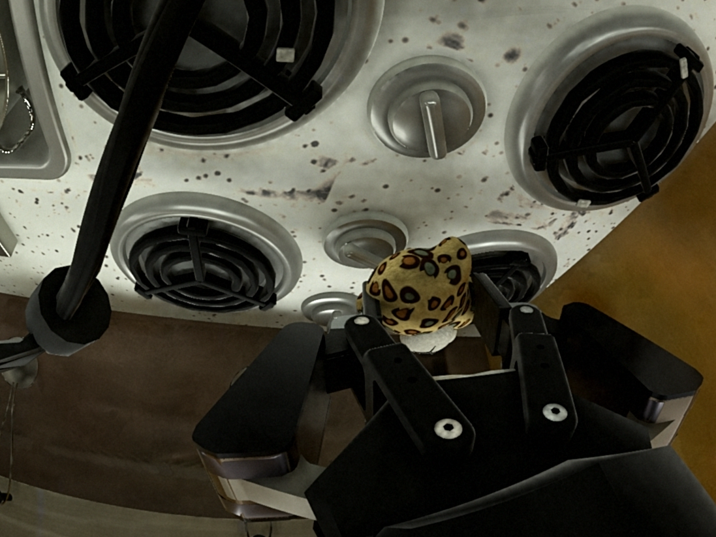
camera depth of the stove knob at pixel (418, 88) (cm) = 13.2
depth reading for the hanging utensil at pixel (19, 382) (cm) = 19.3
the point at (504, 382) range from camera (cm) = 9.3
line length the point at (57, 444) to the hanging utensil at pixel (19, 382) (cm) = 6.5
